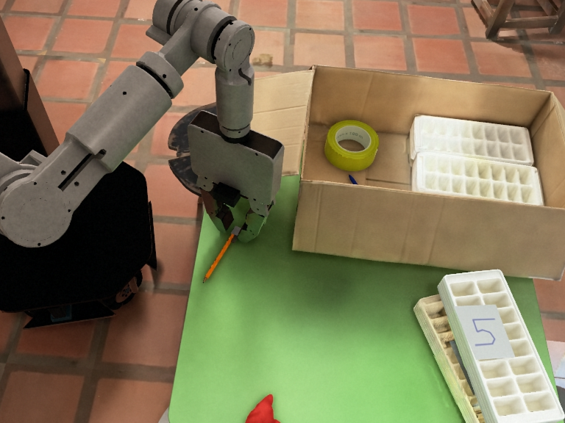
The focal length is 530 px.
Please tell me the depth of the open cardboard box near (333, 208) as seen from the camera. (in centimetres)
Answer:
95.6
Point (314, 13) is how far from the camera? (in centimetres)
Answer:
260.6
Depth ordering question: the yellow tape roll near (360, 164) in front of point (67, 84) relative to the camera? Reply YES or NO.
Answer:
YES
the depth at point (346, 335)? (in centimetres)
Answer:
96.5
Quick check: how far is the open cardboard box near (333, 208) from the yellow tape roll near (360, 164)? (in centimetres)
Answer:
22.7
From where this photo was taken, how far away is point (259, 22)? (in centimetres)
Answer:
254.2
Depth-wise, how much farther is point (145, 14) than point (196, 359)? (in centimetres)
Answer:
160.6
Say the depth of point (317, 264). (in centimetres)
Answer:
104.1
